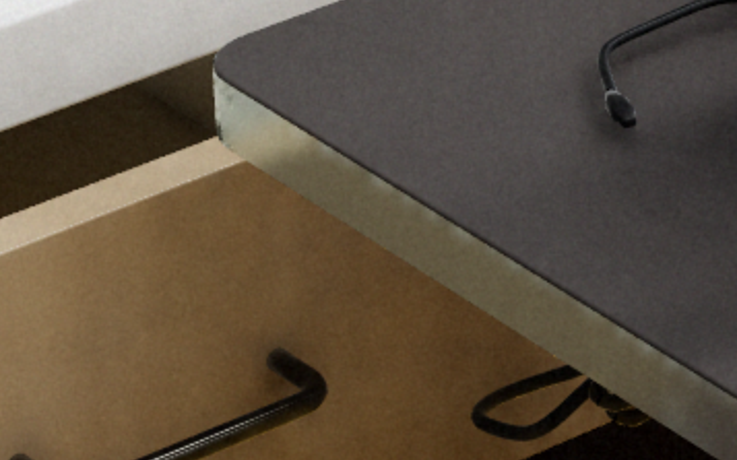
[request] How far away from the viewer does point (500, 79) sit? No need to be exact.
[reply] 6 ft
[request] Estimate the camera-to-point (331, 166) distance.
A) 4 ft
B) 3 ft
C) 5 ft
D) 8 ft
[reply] C
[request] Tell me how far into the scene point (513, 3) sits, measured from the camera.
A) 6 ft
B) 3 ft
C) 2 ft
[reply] A
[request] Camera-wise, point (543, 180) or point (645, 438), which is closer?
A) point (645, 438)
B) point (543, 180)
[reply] B
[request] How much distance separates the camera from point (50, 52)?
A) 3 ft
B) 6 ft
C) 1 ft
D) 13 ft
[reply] B
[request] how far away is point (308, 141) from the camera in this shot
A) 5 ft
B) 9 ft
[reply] A
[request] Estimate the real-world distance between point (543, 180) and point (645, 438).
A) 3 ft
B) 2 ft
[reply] A
